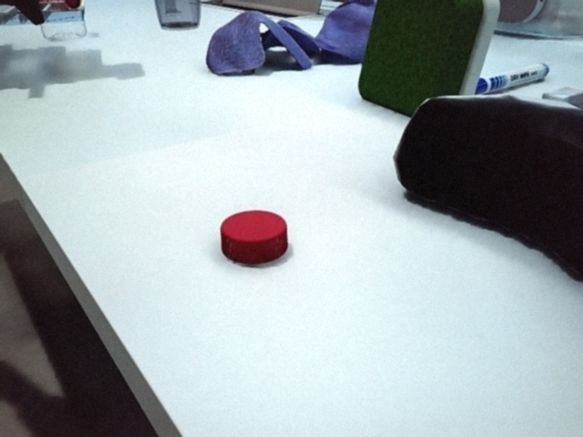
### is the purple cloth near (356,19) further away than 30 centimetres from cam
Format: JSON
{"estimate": true}

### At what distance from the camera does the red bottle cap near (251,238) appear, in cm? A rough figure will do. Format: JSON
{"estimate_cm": 24}

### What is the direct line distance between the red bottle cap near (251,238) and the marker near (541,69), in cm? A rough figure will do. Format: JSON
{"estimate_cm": 43}

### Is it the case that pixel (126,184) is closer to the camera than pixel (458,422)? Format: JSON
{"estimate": false}

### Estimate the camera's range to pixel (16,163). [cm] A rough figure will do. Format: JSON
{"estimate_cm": 36}

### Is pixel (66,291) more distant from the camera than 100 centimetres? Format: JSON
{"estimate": true}

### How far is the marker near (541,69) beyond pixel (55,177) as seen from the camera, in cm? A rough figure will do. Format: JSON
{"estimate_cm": 20}

